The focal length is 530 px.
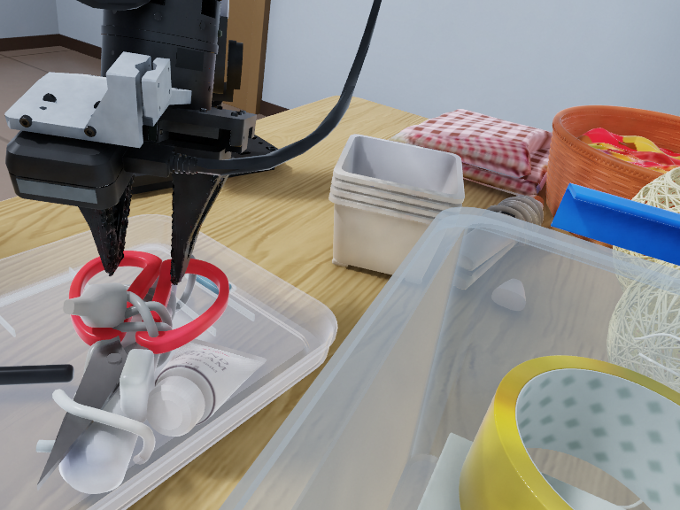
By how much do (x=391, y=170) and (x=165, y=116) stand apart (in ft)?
0.87

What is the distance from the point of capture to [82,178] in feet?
0.64

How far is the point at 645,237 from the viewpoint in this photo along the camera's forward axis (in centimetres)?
23.6

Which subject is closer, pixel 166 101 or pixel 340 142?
pixel 166 101

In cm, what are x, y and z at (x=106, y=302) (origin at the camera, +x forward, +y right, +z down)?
(26.3, -11.9, 2.4)

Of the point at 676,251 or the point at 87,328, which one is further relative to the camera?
the point at 87,328

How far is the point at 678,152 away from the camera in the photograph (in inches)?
27.30

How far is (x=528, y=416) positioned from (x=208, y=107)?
0.21 metres

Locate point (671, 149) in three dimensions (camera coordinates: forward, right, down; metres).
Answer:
(0.696, 0.415, -0.133)

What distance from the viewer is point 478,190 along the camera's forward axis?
0.64m

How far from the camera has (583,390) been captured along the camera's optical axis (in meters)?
0.21

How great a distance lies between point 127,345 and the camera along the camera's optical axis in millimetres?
279

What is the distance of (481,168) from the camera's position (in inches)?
26.60

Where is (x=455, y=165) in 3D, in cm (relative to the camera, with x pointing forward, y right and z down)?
(45.3, 9.6, -7.5)

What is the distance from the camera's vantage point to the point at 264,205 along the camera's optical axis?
52.0cm

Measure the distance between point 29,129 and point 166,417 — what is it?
0.14 meters

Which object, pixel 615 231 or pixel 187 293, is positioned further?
pixel 187 293

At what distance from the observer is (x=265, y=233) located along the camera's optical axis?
47.5 cm

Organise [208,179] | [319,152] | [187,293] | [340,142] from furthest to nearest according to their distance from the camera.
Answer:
1. [340,142]
2. [319,152]
3. [187,293]
4. [208,179]

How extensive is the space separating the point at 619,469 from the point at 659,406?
0.04 metres

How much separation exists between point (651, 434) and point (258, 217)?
364 mm

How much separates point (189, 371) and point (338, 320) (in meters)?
0.15

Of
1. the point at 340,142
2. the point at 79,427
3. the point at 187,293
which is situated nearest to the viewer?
the point at 79,427
